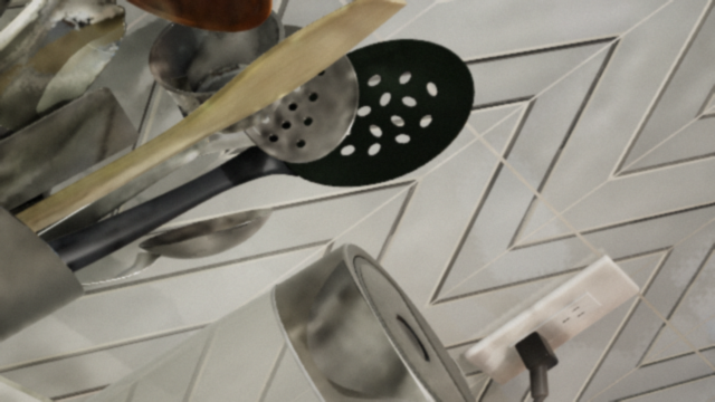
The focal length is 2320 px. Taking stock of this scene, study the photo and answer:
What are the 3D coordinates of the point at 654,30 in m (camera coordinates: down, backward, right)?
(-0.100, -1.369, 0.175)

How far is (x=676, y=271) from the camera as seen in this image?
165.8 cm

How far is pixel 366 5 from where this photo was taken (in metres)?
1.009

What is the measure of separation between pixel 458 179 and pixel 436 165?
30mm

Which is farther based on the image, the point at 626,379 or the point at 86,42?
the point at 626,379

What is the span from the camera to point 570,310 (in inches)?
63.23

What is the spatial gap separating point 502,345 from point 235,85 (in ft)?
2.057

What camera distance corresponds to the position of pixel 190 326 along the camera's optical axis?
1.390m

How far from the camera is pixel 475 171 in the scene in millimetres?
1403

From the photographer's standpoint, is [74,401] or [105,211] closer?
[105,211]

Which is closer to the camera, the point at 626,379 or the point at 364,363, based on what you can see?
the point at 364,363

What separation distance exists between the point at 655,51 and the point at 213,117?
1.423ft

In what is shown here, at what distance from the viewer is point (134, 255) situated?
1296 mm

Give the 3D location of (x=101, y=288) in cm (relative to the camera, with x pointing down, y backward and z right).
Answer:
(4.9, -130.7, -14.4)

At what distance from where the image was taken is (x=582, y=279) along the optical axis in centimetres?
158.0

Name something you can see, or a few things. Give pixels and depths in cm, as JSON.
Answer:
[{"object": "grey turner", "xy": [37, 149], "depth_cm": 105.9}, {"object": "black slotted spoon", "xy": [449, 76], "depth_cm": 115.3}, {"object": "wooden spatula", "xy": [303, 63], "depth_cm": 103.4}, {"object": "steel serving spoon", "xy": [196, 243], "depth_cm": 107.9}]

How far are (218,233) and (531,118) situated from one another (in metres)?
0.354

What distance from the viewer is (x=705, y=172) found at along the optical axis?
155.2 centimetres
